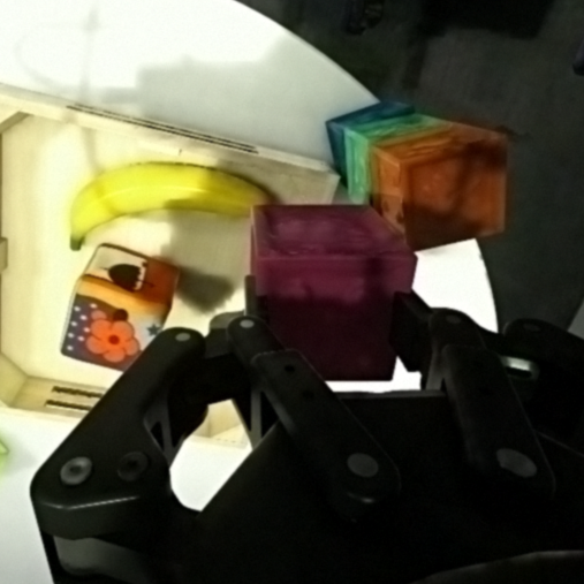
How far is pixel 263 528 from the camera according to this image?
69 mm

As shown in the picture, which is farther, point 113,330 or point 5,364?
point 5,364

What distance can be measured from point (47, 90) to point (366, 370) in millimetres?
325

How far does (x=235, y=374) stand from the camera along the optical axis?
0.120 metres

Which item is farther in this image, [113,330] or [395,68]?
[395,68]

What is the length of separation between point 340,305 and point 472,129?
0.153m

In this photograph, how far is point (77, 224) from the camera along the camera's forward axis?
1.071 ft

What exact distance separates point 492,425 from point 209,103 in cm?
32.2

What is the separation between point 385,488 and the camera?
0.070 meters

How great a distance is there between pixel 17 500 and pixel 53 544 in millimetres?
586

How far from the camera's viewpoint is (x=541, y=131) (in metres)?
1.172

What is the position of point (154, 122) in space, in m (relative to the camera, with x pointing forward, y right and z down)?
(0.317, -0.116, -0.140)

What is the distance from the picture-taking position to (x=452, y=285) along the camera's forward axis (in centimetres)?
45.6

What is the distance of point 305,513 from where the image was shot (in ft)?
0.236

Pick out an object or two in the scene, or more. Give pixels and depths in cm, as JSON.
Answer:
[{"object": "yellow banana", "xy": [121, 196], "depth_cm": 31.3}, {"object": "orange block", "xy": [450, 189], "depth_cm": 23.2}, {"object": "blue block", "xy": [381, 107], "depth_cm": 34.9}, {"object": "colourful activity cube", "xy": [135, 304], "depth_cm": 31.5}]

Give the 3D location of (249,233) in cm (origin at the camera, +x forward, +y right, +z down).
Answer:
(38.5, -4.6, -5.8)

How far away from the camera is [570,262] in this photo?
4.564ft
